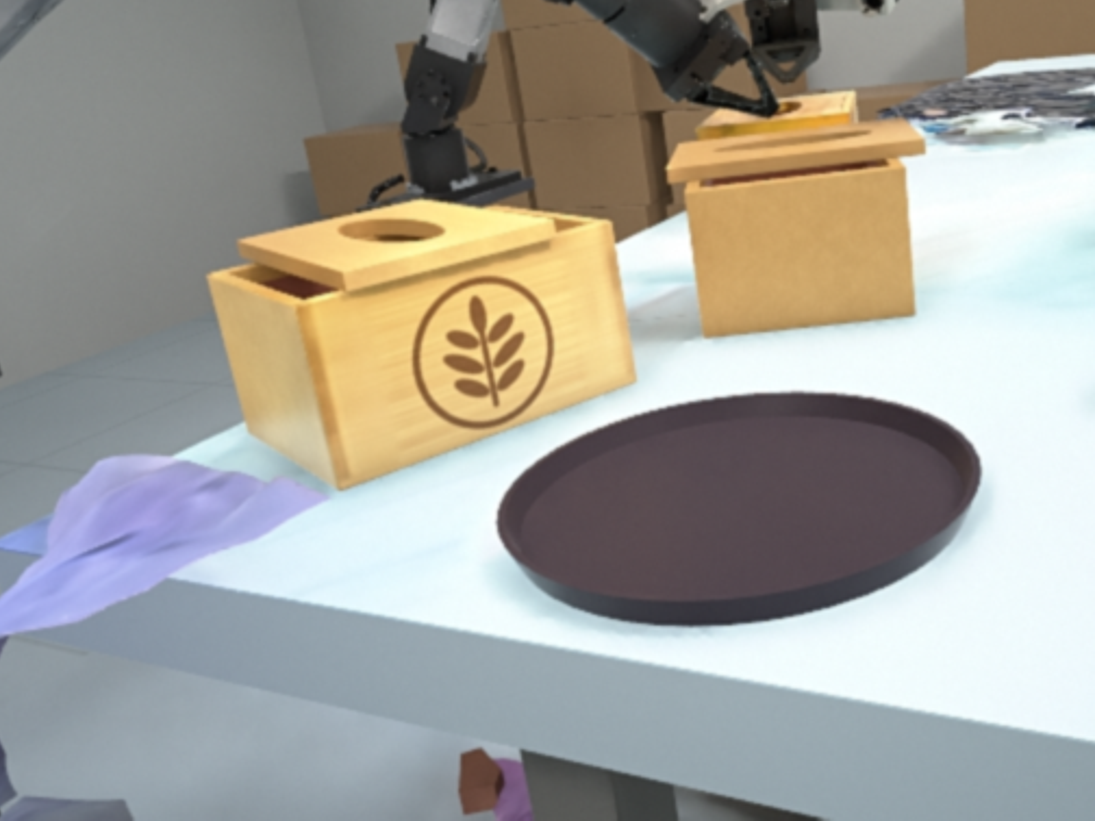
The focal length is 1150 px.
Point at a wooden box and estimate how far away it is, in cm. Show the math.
Pixel: (561, 316)
Edge pixels: (236, 391), (623, 299)
Apparent size = sqrt((623 - 236)^2 + (391 - 299)^2) = 398 px
Real size: about 19.2 cm
Depth = focal length * real size / apparent size = 1150 * 19.2 / 398 = 55.5 cm
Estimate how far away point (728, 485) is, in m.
0.447
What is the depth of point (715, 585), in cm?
37.4
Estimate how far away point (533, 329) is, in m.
0.543
